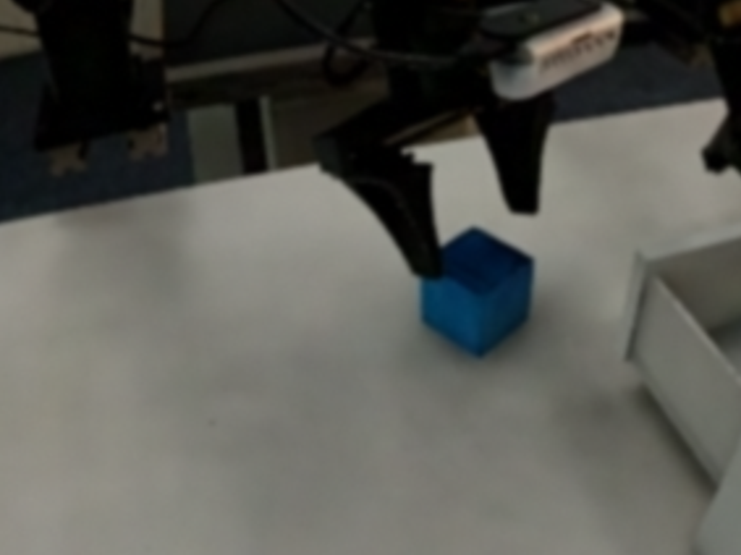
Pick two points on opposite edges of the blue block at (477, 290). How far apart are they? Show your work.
Actual span ≈ 6.9 cm
Edge pixels: (447, 337), (510, 243)
Span in the image = √((510 − 447)² + (337 − 243)²) = 113 px
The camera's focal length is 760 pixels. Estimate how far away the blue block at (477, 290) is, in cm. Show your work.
Depth = focal length × actual span / span in the image = 760 × 6.9 / 113 = 46.4 cm
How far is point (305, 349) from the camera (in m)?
0.450
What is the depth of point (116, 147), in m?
2.109
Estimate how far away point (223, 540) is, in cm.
33.6
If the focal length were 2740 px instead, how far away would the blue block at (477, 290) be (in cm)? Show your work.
Depth = focal length × actual span / span in the image = 2740 × 6.9 / 113 = 167.3 cm
